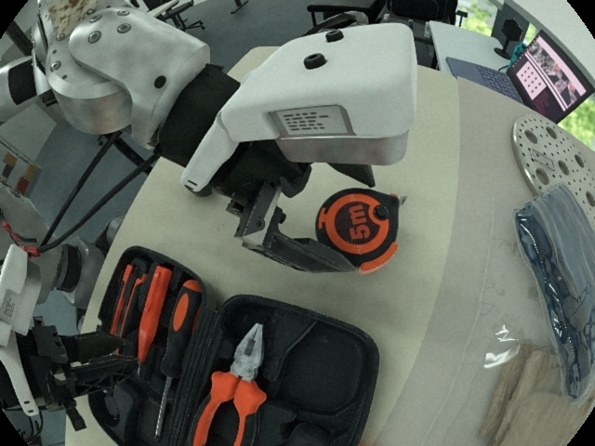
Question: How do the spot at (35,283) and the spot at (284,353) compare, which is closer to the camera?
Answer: spot at (35,283)

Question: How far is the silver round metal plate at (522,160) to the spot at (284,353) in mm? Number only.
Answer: 342

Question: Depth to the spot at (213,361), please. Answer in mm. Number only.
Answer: 169

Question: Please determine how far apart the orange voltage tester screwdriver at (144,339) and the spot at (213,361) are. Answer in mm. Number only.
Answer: 83

